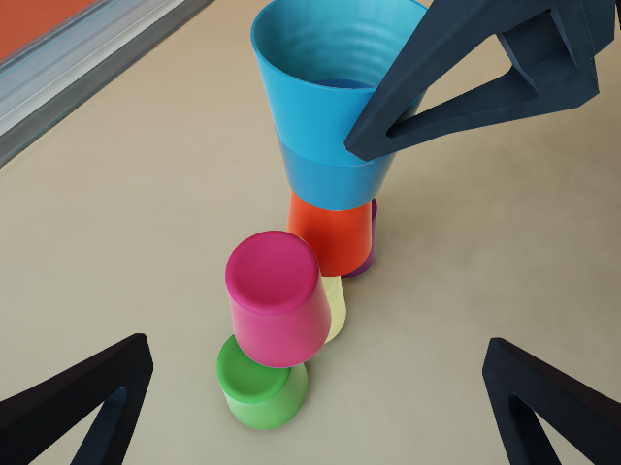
farther from lens, the pink plastic cup near (256,281) or the green plastic cup near (246,384): the green plastic cup
the point at (365,53) rearward offset from the point at (114,456): 4 inches
est. distance the green plastic cup near (246,384) to the point at (365,53): 9 inches
the point at (584,42) camera distance: 4 inches
distance between the pink plastic cup near (256,281) and the point at (584,42): 7 inches
the point at (227,254)/the point at (259,365) farther from lens: the point at (227,254)
the point at (620,237) camera distance: 17 inches
